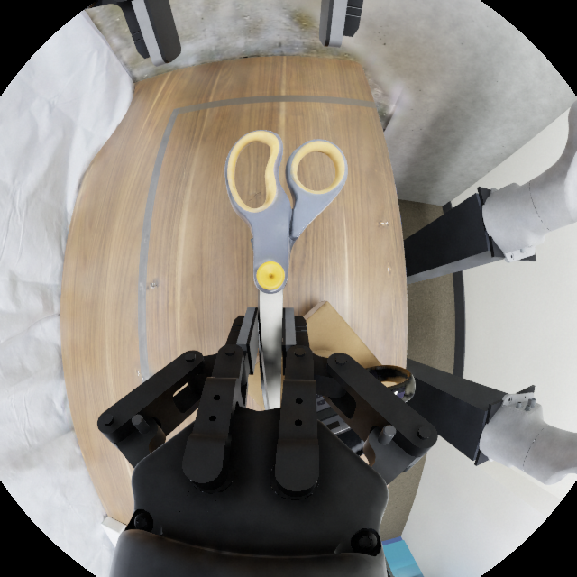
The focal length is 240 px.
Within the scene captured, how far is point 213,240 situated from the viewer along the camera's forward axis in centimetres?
38.7

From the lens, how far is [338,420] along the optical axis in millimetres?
205

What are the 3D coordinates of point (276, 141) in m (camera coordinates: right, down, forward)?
(-0.008, -0.101, 0.142)

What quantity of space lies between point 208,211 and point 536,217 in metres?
0.620

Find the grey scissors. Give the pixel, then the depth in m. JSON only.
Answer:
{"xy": [269, 234], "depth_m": 0.138}

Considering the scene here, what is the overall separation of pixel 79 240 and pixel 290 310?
552mm

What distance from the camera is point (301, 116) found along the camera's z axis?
16.31 inches

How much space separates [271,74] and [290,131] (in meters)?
0.230

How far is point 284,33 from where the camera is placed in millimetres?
363

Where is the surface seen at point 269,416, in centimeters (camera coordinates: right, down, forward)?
(-0.7, 4.5, 7.7)

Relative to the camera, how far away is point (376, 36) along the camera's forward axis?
1.114 ft

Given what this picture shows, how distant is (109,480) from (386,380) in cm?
67.4

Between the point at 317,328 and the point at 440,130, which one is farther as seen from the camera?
the point at 440,130

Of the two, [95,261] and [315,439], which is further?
[95,261]

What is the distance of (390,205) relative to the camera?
1.293ft

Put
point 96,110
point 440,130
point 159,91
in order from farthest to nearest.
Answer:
point 440,130
point 159,91
point 96,110

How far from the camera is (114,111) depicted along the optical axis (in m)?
0.391

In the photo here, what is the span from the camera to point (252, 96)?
422 millimetres
